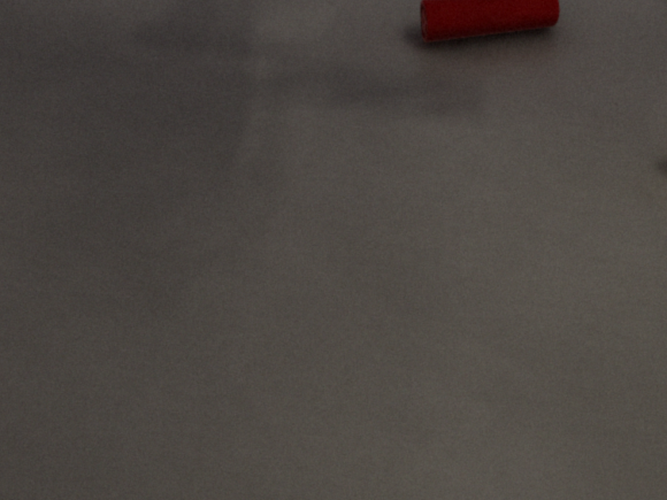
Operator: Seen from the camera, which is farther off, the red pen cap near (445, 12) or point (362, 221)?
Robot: The red pen cap near (445, 12).
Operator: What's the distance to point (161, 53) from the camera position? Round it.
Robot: ~34 centimeters.
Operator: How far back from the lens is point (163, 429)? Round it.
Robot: ~22 centimeters.
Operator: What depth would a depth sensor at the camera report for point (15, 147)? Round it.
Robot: ~29 centimeters.
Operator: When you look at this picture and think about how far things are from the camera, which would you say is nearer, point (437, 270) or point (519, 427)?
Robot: Point (519, 427).
